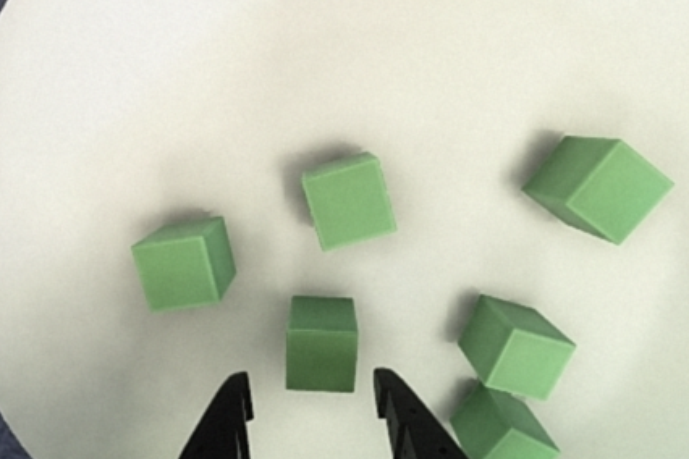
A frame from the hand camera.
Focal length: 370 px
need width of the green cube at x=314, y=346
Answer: 2.0 centimeters
